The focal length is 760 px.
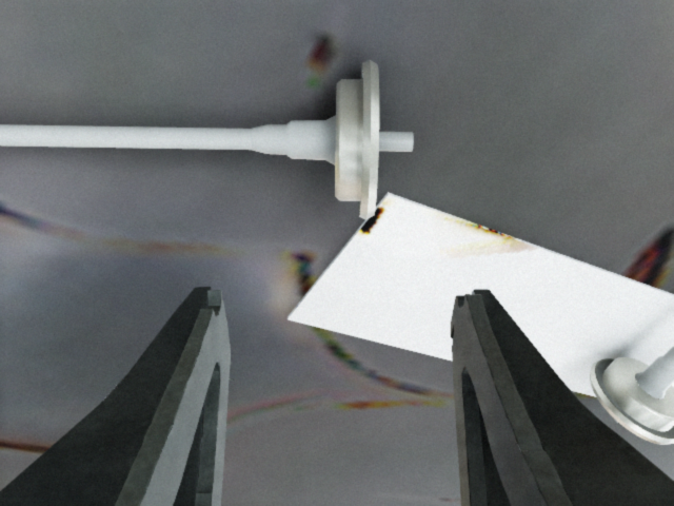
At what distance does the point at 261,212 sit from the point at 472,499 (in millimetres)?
96

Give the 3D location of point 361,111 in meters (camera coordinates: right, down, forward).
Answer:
(0.005, -0.027, 0.145)

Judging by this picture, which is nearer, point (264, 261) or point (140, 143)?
point (140, 143)

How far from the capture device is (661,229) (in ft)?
0.68

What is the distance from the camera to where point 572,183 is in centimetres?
19.2

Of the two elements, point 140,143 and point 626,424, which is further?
point 626,424

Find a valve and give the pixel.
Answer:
(358, 103)

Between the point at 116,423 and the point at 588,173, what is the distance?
0.14 m

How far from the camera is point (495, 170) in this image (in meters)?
0.19

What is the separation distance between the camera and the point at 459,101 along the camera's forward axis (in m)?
0.17

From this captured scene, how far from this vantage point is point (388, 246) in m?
0.20

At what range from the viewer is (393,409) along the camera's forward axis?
0.26 m

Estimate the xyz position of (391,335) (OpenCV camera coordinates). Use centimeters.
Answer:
(1.6, 2.5, 22.6)

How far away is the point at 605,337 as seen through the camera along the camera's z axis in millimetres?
236

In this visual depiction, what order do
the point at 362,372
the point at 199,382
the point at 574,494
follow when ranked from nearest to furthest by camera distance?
the point at 574,494, the point at 199,382, the point at 362,372

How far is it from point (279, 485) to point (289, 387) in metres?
0.06

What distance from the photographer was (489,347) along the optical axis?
0.348 feet

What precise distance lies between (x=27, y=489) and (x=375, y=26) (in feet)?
0.37
